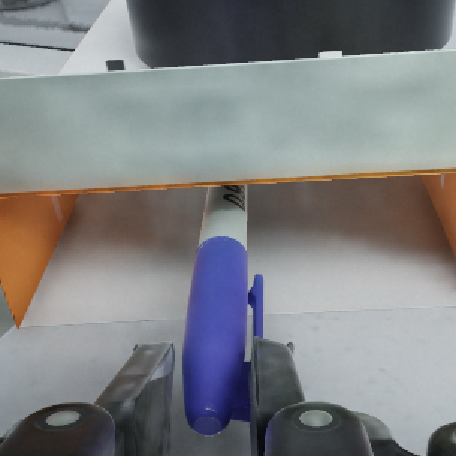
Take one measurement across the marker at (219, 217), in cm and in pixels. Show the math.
True size ≈ 1.1 cm
Endpoints: (203, 217), (246, 217)
Size in pixels = 246 − 203 = 43 px
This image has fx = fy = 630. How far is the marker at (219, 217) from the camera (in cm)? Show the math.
Distance from the camera = focal length × true size ÷ size in pixels = 630 × 1.1 ÷ 43 = 16.1 cm
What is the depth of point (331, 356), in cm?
15.6
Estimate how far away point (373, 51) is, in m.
0.19
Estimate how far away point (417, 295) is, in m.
0.17
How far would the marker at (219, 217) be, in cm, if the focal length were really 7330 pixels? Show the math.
Distance from the camera = focal length × true size ÷ size in pixels = 7330 × 1.1 ÷ 43 = 187.5 cm
